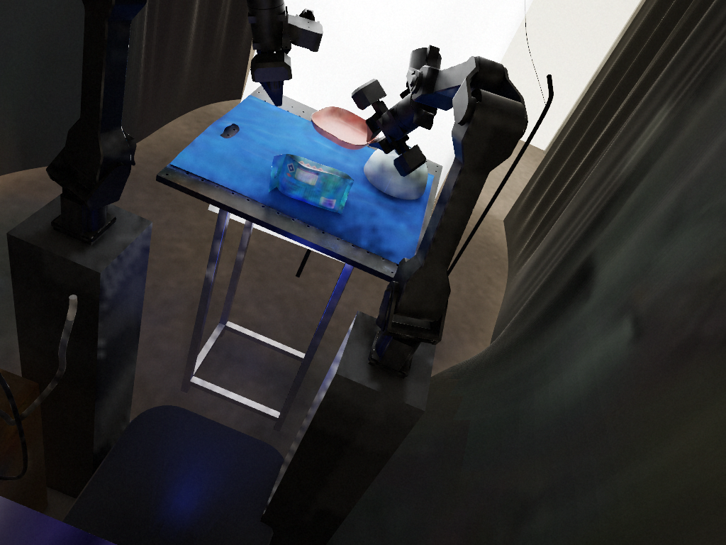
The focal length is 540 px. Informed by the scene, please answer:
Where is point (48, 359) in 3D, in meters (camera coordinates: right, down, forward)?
(-0.533, 0.147, 0.914)

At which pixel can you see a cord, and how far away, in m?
(64, 333), 0.633 m

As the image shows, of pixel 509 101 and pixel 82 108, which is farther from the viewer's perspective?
pixel 82 108

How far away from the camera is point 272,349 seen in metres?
1.666

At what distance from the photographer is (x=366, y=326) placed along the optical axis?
0.861 meters

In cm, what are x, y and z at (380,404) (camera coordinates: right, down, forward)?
(2.5, 19.3, 78.9)

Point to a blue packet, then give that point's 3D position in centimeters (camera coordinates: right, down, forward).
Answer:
[313, 191], at (-9.3, -15.2, 101.9)

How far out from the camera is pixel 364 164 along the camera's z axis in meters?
1.227

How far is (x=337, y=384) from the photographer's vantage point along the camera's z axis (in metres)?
0.784

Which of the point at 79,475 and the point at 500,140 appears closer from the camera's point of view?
the point at 500,140

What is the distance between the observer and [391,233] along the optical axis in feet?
3.488

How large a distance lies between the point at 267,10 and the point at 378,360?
1.813 ft

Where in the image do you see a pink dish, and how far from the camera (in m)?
[338, 130], 1.131 m

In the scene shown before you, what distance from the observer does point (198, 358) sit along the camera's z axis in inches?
60.24

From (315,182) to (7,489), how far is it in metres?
0.764

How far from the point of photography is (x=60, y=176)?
0.736 metres

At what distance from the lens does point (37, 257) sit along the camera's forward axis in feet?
2.519

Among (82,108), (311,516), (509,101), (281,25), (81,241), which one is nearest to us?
(509,101)

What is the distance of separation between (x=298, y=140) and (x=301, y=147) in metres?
0.028

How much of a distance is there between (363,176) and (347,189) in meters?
0.168
